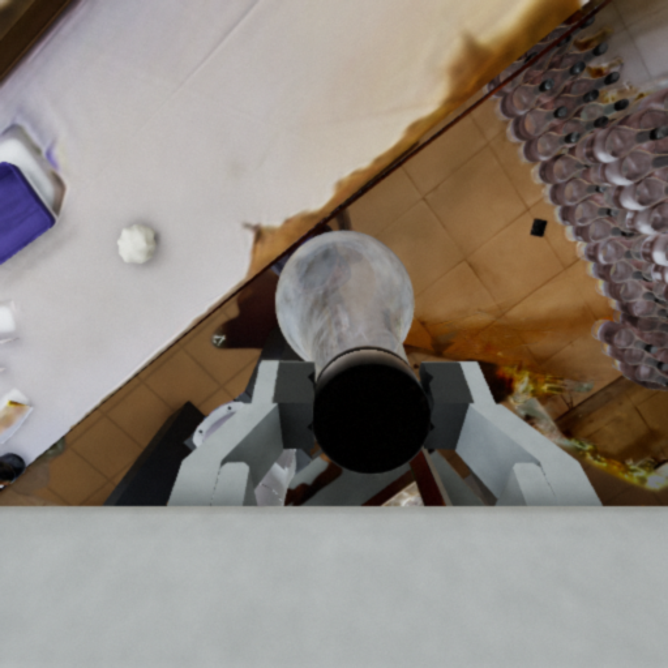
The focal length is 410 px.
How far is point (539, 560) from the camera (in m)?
0.059
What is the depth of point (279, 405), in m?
0.096
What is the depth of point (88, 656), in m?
0.050
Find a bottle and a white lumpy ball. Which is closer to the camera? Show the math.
Bottle: at (332, 278), depth: about 19.6 cm
White lumpy ball: at (135, 247), depth: about 38.0 cm
Comparison: 19.6 < 38.0
Closer to the camera: bottle
